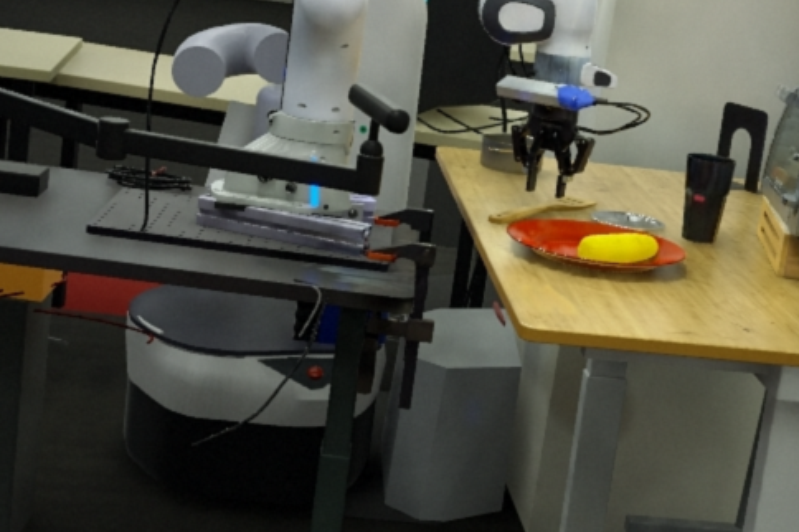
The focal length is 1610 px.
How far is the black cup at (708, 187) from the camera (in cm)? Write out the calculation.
Physical span ≈ 14.3 cm
Opposite edges: (704, 242), (712, 155)
Span in pixels = √((712 − 704)² + (242 − 155)²) = 87 px
Depth = focal length × physical span ÷ span in pixels = 1610 × 14.3 ÷ 87 = 264.6 cm
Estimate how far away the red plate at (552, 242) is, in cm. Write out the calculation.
Physical span ≈ 25.3 cm
Opposite edges: (507, 233), (684, 259)
Span in pixels = √((684 − 507)² + (259 − 233)²) = 179 px
Depth = focal length × physical span ÷ span in pixels = 1610 × 25.3 ÷ 179 = 227.6 cm
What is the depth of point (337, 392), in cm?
260.5
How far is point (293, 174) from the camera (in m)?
2.026
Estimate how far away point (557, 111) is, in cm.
250.5
